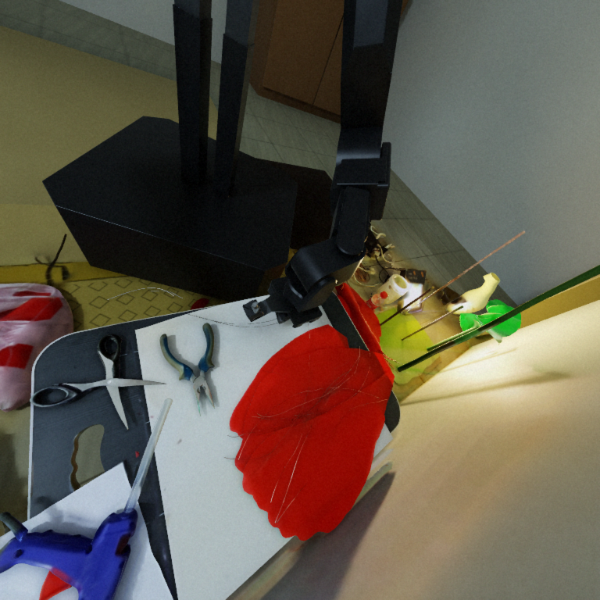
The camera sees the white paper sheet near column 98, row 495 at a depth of 0.28 m.
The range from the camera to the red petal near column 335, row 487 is 0.37 m.
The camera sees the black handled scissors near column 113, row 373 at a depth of 0.34 m.
